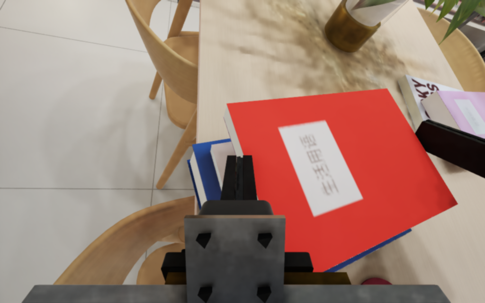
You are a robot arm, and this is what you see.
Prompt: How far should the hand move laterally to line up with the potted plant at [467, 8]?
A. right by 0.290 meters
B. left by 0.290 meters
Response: A. right by 0.290 meters

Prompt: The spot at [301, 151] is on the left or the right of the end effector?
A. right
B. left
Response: A. right

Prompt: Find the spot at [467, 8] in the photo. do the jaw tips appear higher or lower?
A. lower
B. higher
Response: A. lower

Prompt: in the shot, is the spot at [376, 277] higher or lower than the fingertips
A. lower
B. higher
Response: A. lower

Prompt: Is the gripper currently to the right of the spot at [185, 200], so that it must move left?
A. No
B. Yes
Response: B. Yes

